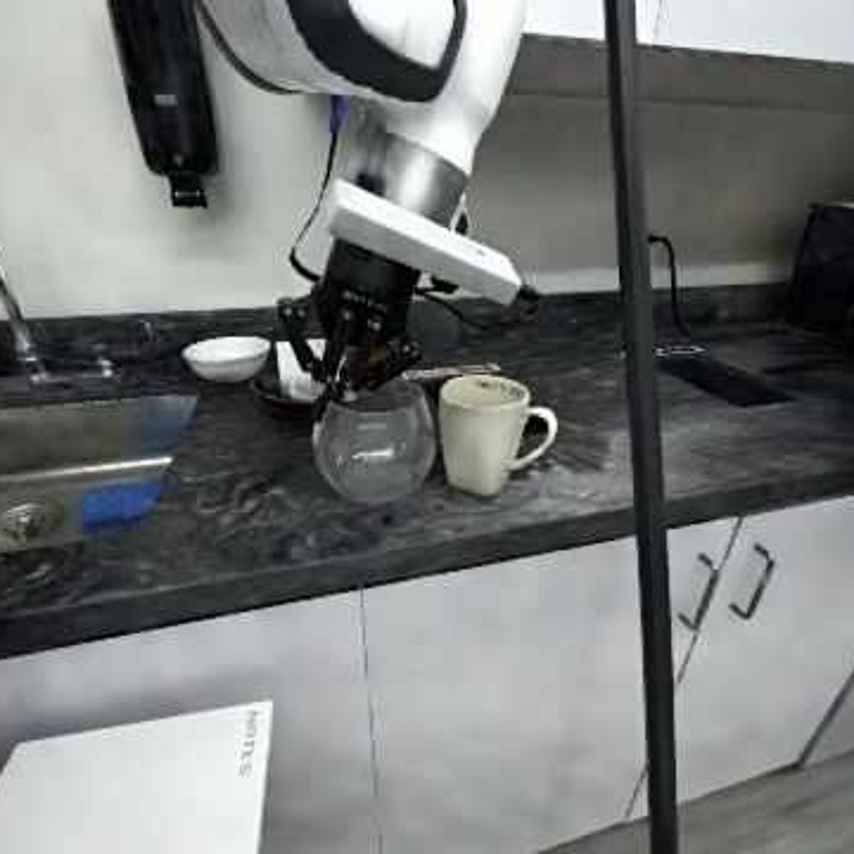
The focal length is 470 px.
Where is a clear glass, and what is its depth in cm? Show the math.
Pixel: (390, 418)
Edges: (316, 464), (433, 425)
Span in the image = sqrt((433 - 316)**2 + (464 - 425)**2) = 123 px
True span ~ 11.2 cm
Depth = focal length * true span / span in the image = 470 * 11.2 / 123 = 42.8 cm
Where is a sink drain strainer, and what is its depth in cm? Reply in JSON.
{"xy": [10, 537], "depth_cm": 69.7}
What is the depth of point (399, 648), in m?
0.50
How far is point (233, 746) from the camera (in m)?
0.39
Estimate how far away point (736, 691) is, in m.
0.75
